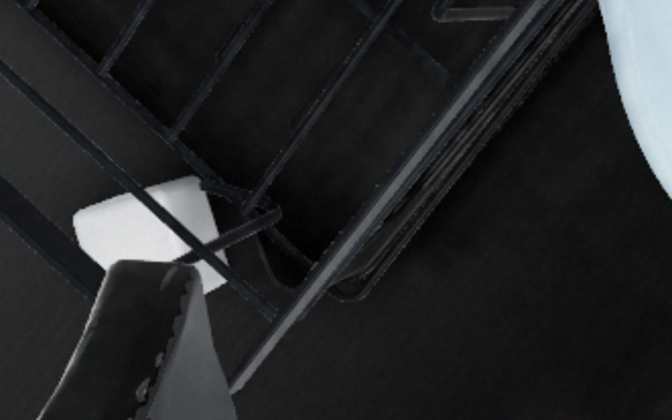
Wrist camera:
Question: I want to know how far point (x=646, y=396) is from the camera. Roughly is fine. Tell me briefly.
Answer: The distance from the camera to point (x=646, y=396) is 48 centimetres.

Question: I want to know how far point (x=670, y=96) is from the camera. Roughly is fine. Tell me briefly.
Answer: The distance from the camera to point (x=670, y=96) is 22 centimetres.

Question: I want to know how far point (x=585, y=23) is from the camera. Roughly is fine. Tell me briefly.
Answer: The distance from the camera to point (x=585, y=23) is 45 centimetres.

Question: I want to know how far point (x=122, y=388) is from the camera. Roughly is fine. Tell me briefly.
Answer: The distance from the camera to point (x=122, y=388) is 12 centimetres.

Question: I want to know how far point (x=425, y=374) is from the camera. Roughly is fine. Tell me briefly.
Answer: The distance from the camera to point (x=425, y=374) is 50 centimetres.

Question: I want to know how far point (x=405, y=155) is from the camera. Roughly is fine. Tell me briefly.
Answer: The distance from the camera to point (x=405, y=155) is 35 centimetres.

